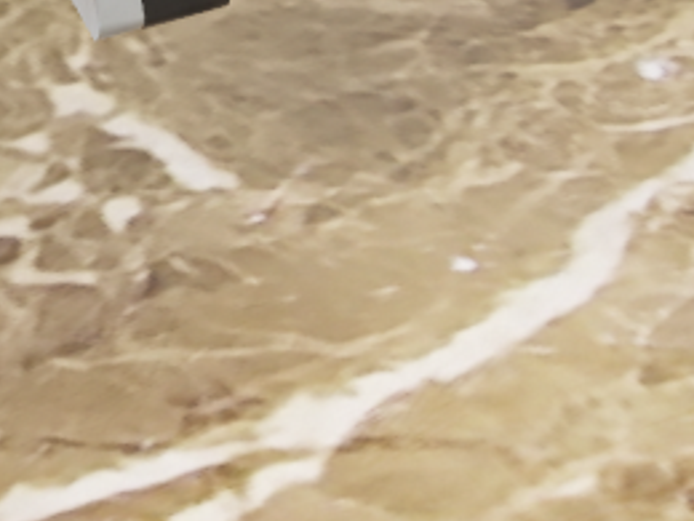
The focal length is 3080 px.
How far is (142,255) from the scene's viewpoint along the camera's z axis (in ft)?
1.449

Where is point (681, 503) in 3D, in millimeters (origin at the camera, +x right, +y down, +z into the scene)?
(43, 31, 393)

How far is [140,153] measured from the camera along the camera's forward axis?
46.1 centimetres

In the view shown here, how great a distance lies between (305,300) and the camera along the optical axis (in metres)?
0.431

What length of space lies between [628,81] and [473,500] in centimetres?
9.3

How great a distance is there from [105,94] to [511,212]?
0.071 meters

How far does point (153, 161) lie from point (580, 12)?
0.238 feet

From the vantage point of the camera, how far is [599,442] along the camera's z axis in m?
0.403

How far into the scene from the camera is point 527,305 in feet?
1.398

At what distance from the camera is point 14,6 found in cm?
49.5

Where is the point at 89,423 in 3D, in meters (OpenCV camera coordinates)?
(-0.035, 0.022, 0.414)

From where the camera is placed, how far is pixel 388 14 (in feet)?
1.588

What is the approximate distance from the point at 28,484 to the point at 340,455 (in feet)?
0.136

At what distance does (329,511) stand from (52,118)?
0.100 meters

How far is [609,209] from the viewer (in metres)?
0.441

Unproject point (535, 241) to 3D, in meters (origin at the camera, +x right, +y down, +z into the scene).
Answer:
(0.027, -0.003, 0.437)

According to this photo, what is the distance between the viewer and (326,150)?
45.8cm
